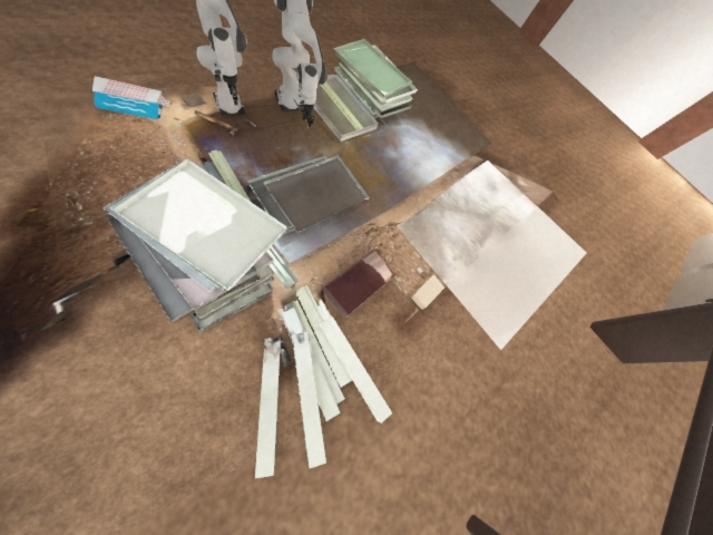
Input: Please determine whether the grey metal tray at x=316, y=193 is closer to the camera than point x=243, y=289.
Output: No
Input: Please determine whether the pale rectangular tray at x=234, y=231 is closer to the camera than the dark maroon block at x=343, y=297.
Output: Yes
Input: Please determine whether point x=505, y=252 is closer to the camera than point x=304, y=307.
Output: No
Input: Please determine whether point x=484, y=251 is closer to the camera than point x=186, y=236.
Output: No
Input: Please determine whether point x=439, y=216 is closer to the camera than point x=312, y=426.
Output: No
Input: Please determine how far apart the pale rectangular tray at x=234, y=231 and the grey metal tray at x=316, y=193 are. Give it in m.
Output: Roughly 0.7 metres
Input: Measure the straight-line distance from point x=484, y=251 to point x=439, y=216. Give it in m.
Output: Roughly 0.4 metres
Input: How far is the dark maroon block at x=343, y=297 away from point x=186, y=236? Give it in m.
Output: Roughly 0.8 metres
